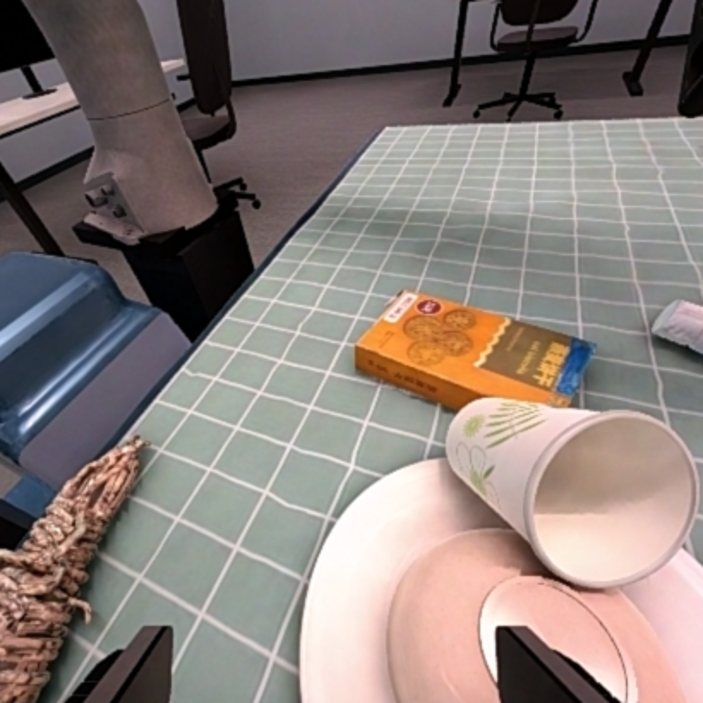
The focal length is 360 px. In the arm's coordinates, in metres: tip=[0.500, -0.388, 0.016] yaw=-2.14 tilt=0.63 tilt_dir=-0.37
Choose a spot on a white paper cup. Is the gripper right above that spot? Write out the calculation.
White paper cup: pixel (597, 503)
Where the gripper would land: (350, 671)
Error right in the image ~ 0.128 m
Error up in the image ~ 0.060 m
Image right, in the arm's axes = (cos(yaw), sin(yaw)) = (cos(-2.14), sin(-2.14)) = (-0.539, -0.842)
Image up, in the arm's axes = (-sin(yaw), cos(yaw)) = (0.842, -0.539)
Move = error right * image right + error up * image up = 0.128 * (-0.539, -0.842) + 0.060 * (0.842, -0.539) = (-0.018, -0.140) m
Target = tip + move = (0.500, -0.388) + (-0.018, -0.140) = (0.482, -0.528) m
Distance to move = sqrt((-0.018)**2 + (-0.140)**2) = 0.141 m
Lined up (within 0.02 m)? 0.141 >= 0.02, so no
